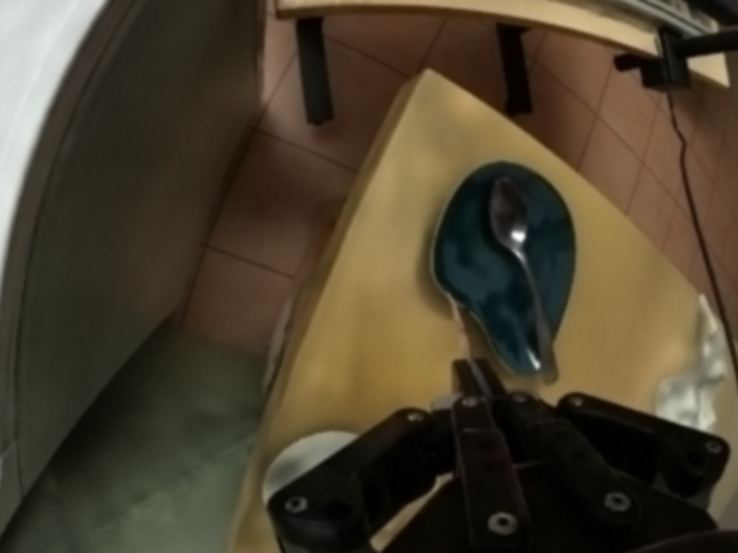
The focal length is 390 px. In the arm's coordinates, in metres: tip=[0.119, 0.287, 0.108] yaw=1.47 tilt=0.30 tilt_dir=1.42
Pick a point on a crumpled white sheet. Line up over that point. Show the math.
Crumpled white sheet: pixel (707, 361)
Where the gripper would land: (398, 323)
Error right in the picture ~ 0.398 m
Error up in the picture ~ -0.102 m
Picture right, in the arm's axes = (cos(yaw), sin(yaw)) = (cos(1.47), sin(1.47)) = (0.101, 0.995)
Picture up, in the arm's axes = (-sin(yaw), cos(yaw)) = (-0.995, 0.101)
Move = error right * picture right + error up * picture up = 0.398 * (0.101, 0.995) + (-0.102) * (-0.995, 0.101) = (0.142, 0.386) m
Goal = tip + move = (0.119, 0.287) + (0.142, 0.386) = (0.261, 0.673) m
Length of the move = sqrt(0.142**2 + 0.386**2) = 0.411 m
Lined up already (within 0.02 m)? 0.411 >= 0.02, so no
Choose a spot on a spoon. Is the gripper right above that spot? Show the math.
Spoon: pixel (504, 215)
Where the gripper would land: (398, 323)
Error right in the picture ~ 0.075 m
Error up in the picture ~ 0.067 m
Picture right, in the arm's axes = (cos(yaw), sin(yaw)) = (cos(1.47), sin(1.47)) = (0.101, 0.995)
Picture up, in the arm's axes = (-sin(yaw), cos(yaw)) = (-0.995, 0.101)
Move = error right * picture right + error up * picture up = 0.075 * (0.101, 0.995) + 0.067 * (-0.995, 0.101) = (-0.059, 0.081) m
Goal = tip + move = (0.119, 0.287) + (-0.059, 0.081) = (0.060, 0.368) m
Length of the move = sqrt((-0.059)**2 + 0.081**2) = 0.100 m
Lined up (within 0.02 m)? 0.100 >= 0.02, so no
